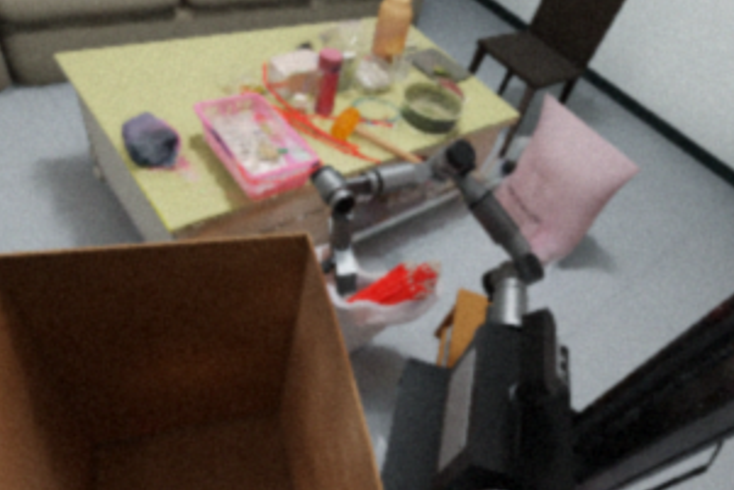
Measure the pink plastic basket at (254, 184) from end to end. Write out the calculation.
True size ≈ 34.0 cm
Endpoints: (220, 97), (294, 190)
Size in the image = sqrt((294 - 220)^2 + (190 - 97)^2) = 119 px
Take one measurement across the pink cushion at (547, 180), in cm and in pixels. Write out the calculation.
True size ≈ 41.8 cm
Endpoints: (519, 156), (594, 219)
Size in the image = sqrt((594 - 519)^2 + (219 - 156)^2) = 98 px
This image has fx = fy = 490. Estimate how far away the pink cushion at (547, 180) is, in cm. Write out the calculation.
Depth = focal length * true size / size in the image = 490 * 41.8 / 98 = 209.0 cm
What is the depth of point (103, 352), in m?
0.987
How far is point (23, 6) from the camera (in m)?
1.797
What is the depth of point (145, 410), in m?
1.226
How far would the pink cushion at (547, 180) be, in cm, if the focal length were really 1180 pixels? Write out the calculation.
Depth = focal length * true size / size in the image = 1180 * 41.8 / 98 = 503.3 cm
